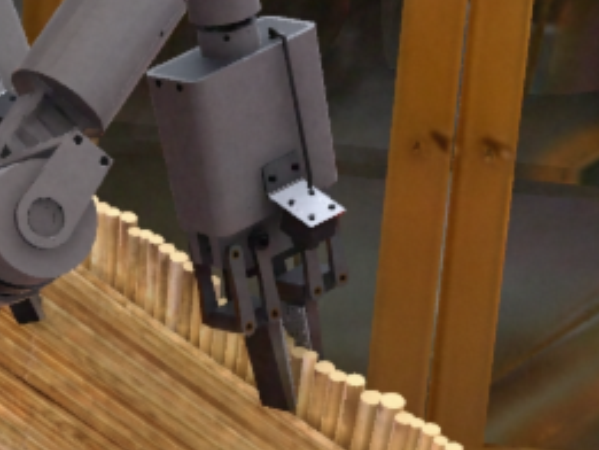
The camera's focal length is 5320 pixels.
please estimate depth for the spot at <512, 157> -> Roughly 4.02 m
please estimate depth for the spot at <308, 51> -> Roughly 2.95 m
please estimate depth for the spot at <1, 334> -> Roughly 3.18 m
please estimate depth for the spot at <28, 301> -> Roughly 3.13 m
please estimate depth for the spot at <214, 400> -> Roughly 3.05 m
please estimate depth for the spot at <154, 276> -> Roughly 3.06 m
how far the spot at <512, 157> from the spot at <214, 400> -> Roughly 1.00 m
What is the depth value of the spot at <19, 253>? -> Roughly 2.66 m
